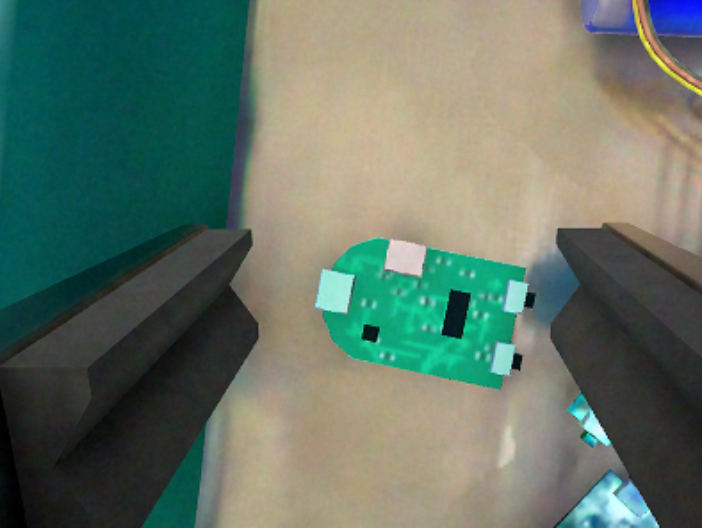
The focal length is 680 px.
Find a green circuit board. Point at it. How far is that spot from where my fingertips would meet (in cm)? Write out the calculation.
Where the fingertips would meet: at (403, 278), depth ~ 12.0 cm
Green circuit board: at (375, 286), depth ~ 13.3 cm
Forward = object depth - fingertip depth = 13.3 - 12.0 = 1.3 cm
Right of the fingertips ~ -0.5 cm
Down from the fingertips ~ 0.1 cm
Distance = sqrt(forward**2 + right**2 + down**2) = sqrt(1.3**2 + (-0.5)**2 + 0.1**2) = 1.4 cm
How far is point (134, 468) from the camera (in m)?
0.069
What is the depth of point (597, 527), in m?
0.128
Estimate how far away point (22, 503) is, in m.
0.060
